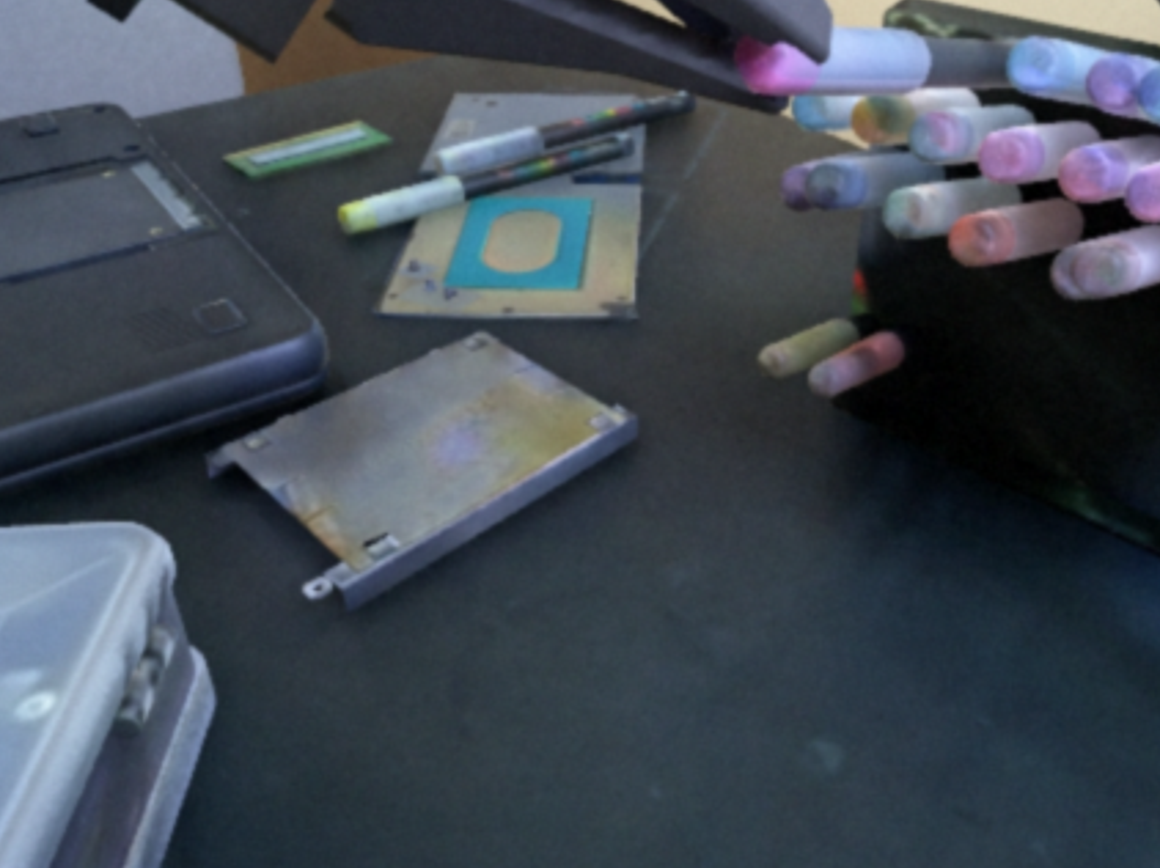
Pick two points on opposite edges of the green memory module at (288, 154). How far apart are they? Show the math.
Physical size ≈ 7.0 cm
Opposite edges: (233, 170), (377, 131)
Size in the image = √((377 − 233)² + (170 − 131)²) = 149 px
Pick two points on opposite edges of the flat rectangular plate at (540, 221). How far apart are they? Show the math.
Physical size ≈ 9.0 cm
Opposite edges: (415, 220), (637, 222)
Size in the image = √((637 − 415)² + (222 − 220)²) = 222 px
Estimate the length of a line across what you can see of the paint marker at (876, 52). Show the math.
Physical size ≈ 1.3 cm
Opposite edges: (876, 27), (876, 96)
Size in the image = 96 − 27 = 69 px
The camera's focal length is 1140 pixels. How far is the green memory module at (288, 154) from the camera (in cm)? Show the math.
Depth = focal length × physical size / size in the image = 1140 × 7.0 / 149 = 53.6 cm
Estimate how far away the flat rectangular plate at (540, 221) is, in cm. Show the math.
Depth = focal length × physical size / size in the image = 1140 × 9.0 / 222 = 46.2 cm
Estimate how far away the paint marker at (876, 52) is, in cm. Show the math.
Depth = focal length × physical size / size in the image = 1140 × 1.3 / 69 = 21.5 cm
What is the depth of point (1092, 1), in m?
1.69
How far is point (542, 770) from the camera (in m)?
0.25
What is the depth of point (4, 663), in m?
0.21
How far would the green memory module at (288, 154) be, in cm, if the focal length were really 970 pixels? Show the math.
Depth = focal length × physical size / size in the image = 970 × 7.0 / 149 = 45.6 cm
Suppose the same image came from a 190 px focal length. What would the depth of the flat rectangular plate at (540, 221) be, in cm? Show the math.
Depth = focal length × physical size / size in the image = 190 × 9.0 / 222 = 7.7 cm
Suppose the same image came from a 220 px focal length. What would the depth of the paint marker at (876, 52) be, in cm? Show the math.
Depth = focal length × physical size / size in the image = 220 × 1.3 / 69 = 4.1 cm
